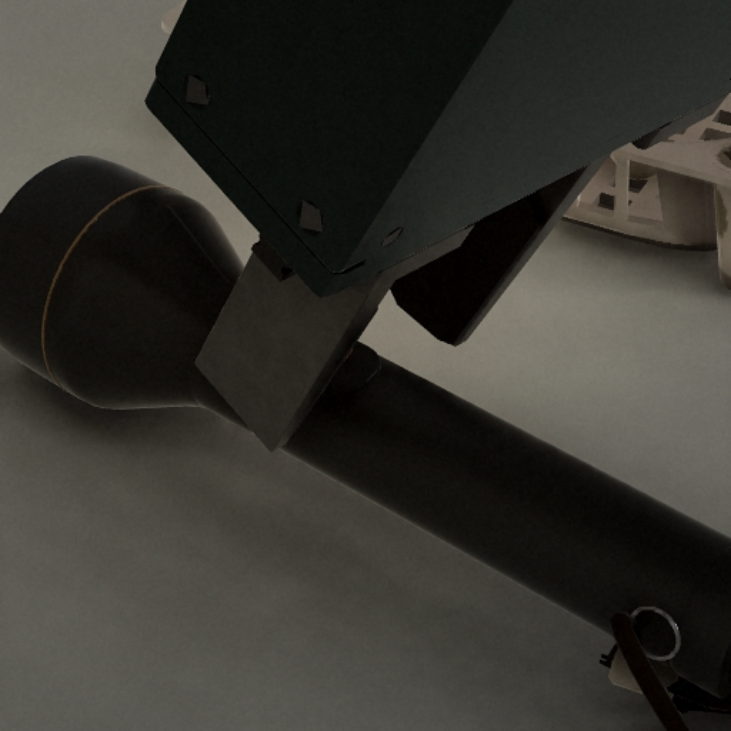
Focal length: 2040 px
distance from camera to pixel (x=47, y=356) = 43.5 centimeters
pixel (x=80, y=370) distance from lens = 43.2 centimeters
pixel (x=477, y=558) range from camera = 39.5 centimeters
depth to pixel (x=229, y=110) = 30.2 centimeters
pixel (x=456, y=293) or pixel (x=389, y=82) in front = Pixel (x=389, y=82)
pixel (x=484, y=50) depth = 26.7 centimeters
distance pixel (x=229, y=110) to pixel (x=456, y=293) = 13.1 centimeters
